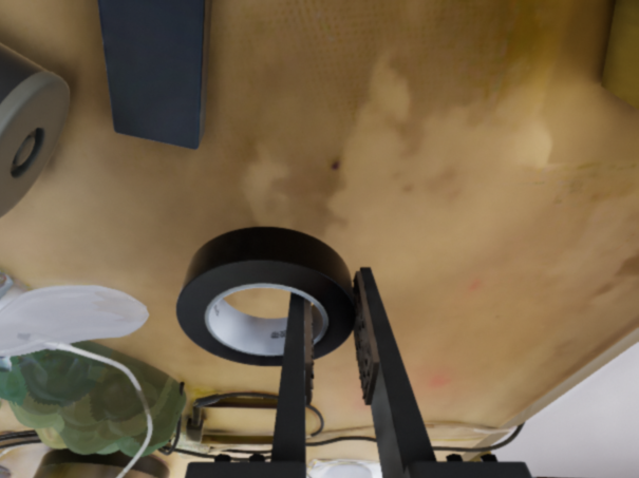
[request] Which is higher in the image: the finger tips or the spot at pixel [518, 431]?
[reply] In the image, the finger tips appear higher than the spot at pixel [518, 431].
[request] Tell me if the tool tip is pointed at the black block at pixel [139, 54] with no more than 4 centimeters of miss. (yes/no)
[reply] No
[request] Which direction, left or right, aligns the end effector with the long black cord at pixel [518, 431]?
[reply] Hmm, right.
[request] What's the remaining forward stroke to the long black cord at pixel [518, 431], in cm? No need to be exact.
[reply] The long black cord at pixel [518, 431] is 7 centimeters ahead.
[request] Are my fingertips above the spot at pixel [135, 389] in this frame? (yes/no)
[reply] Yes.
